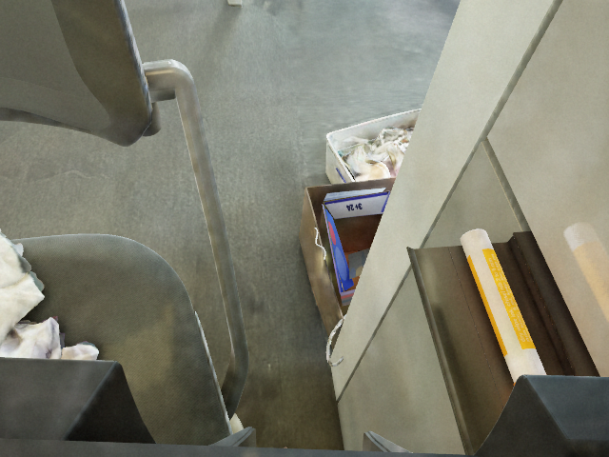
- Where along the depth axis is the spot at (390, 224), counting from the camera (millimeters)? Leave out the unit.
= 575
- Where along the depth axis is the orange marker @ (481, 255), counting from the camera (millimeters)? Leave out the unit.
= 272
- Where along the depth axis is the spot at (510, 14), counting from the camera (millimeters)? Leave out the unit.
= 294
